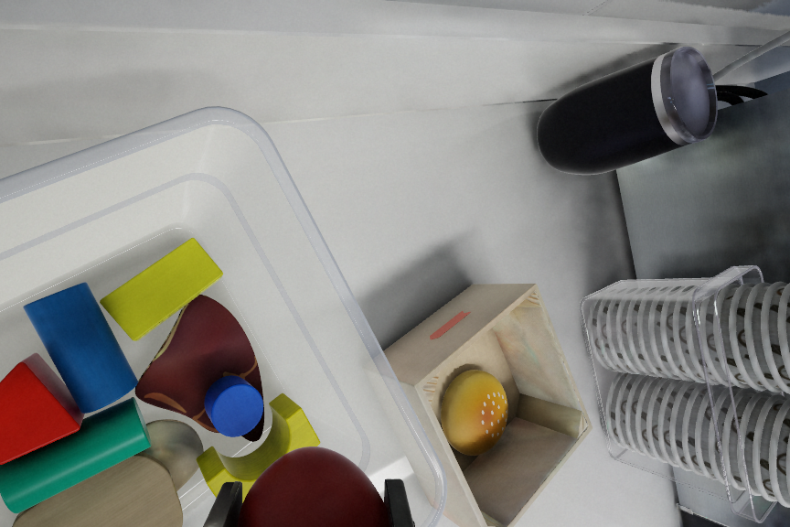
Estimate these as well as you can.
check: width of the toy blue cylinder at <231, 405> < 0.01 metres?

No

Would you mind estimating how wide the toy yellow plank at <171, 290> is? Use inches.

1.1 inches wide.

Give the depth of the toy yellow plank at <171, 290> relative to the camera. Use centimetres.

About 22.7 centimetres.

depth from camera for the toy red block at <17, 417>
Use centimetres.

Close to 17.8 centimetres.

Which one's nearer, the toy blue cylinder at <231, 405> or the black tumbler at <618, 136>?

The toy blue cylinder is closest.

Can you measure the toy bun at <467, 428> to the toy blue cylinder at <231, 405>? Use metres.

Around 0.194 metres.

